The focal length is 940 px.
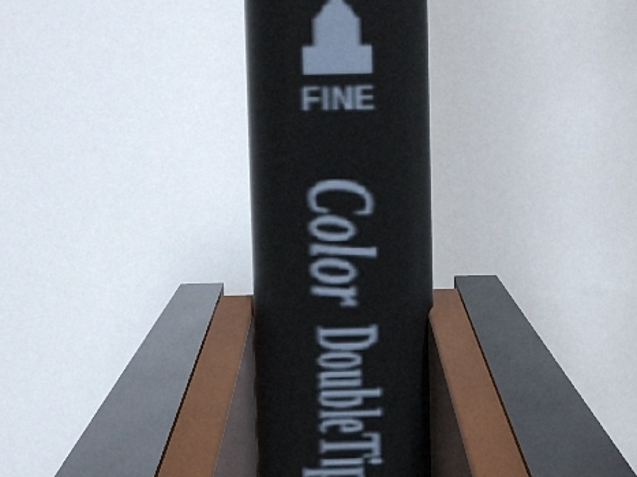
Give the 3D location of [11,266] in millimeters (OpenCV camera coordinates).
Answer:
(-47, 4, 147)

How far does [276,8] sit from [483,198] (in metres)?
0.068

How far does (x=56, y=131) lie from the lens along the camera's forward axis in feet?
0.501

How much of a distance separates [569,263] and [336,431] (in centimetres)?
5.3

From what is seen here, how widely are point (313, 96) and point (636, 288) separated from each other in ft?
0.168

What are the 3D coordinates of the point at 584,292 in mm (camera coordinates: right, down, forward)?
(32, 7, 113)

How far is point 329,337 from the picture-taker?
74mm

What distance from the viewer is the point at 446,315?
0.244 ft

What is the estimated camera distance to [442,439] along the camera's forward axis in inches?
2.61

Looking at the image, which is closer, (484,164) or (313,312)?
(313,312)

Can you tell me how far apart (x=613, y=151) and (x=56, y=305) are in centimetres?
8.7

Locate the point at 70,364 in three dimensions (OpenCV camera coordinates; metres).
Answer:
(-0.039, 0.020, 0.148)

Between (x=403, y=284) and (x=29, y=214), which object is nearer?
(x=403, y=284)

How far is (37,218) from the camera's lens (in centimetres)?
14.9

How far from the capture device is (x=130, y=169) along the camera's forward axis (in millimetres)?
156

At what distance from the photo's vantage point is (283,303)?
0.074m

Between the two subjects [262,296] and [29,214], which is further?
[29,214]

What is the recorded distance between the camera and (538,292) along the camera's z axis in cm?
12.2

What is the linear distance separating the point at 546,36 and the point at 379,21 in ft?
0.180

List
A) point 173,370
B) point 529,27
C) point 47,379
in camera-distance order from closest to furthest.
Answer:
point 173,370
point 529,27
point 47,379

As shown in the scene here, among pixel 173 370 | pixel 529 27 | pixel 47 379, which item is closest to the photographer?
pixel 173 370

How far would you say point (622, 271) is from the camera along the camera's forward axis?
0.352 feet
